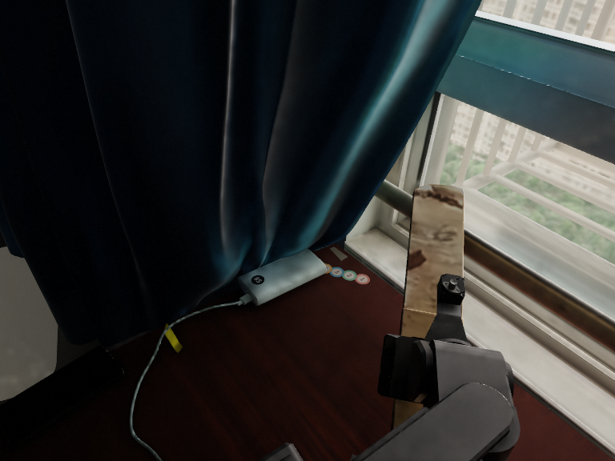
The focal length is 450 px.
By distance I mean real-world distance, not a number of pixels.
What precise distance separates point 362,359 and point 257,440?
199 mm

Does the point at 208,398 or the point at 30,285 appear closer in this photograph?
the point at 208,398

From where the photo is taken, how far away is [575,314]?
0.58 metres

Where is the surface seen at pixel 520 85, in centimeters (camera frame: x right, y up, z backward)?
(28.7, 19.6, -60.1)

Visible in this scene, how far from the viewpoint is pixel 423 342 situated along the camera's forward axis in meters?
0.42

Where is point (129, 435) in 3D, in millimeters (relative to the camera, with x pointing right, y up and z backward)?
(-235, -271, -589)

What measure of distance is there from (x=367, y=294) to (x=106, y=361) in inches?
17.25

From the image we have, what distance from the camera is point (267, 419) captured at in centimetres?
61.2

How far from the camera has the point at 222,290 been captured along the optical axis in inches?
66.64

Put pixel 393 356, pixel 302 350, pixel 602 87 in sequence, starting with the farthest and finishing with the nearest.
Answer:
pixel 302 350 → pixel 602 87 → pixel 393 356

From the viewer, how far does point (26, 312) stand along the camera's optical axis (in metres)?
0.87

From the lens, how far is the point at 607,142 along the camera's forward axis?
1.783 ft

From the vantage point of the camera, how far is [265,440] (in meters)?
0.59

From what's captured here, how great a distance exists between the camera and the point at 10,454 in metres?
0.57

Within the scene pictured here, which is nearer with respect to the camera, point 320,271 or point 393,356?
point 393,356

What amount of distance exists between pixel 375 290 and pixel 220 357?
299mm

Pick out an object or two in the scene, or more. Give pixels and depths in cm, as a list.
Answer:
- long rounded rod (583,311): 57.5 cm
- white charging cable (244,301): 76.3 cm
- white power bank (309,266): 82.4 cm

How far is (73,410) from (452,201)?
0.62 meters
